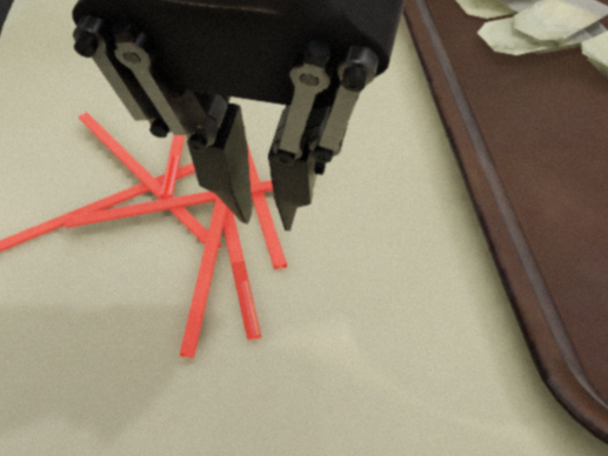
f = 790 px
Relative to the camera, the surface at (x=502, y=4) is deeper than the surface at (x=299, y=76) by 31.8 cm.
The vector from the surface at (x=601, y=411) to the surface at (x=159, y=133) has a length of 18.8 cm.
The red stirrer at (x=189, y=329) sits 34.9 cm from the camera.
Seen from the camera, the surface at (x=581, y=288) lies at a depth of 36.8 cm.
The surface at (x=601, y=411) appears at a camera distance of 30.5 cm.
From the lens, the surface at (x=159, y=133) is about 25.7 cm away.
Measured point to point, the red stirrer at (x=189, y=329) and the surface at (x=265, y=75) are 15.8 cm apart.
